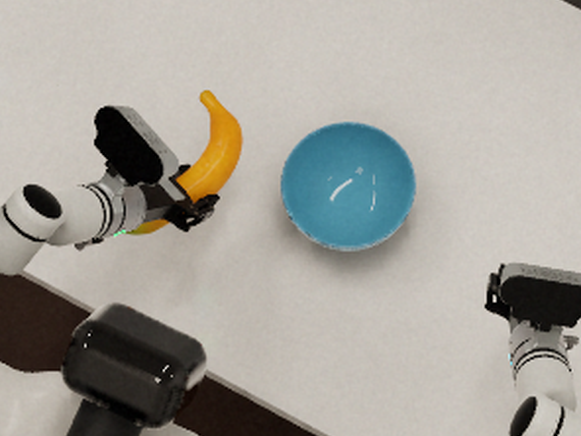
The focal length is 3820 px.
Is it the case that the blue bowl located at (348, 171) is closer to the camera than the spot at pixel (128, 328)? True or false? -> false
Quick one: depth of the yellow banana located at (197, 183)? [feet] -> 13.4 ft
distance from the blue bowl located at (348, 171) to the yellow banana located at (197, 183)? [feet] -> 0.7 ft
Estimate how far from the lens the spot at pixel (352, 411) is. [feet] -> 13.6 ft
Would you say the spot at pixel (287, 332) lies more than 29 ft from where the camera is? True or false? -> false
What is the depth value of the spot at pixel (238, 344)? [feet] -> 13.7 ft
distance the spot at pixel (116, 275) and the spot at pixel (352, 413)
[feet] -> 1.0 ft
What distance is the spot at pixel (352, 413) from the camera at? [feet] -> 13.6 ft
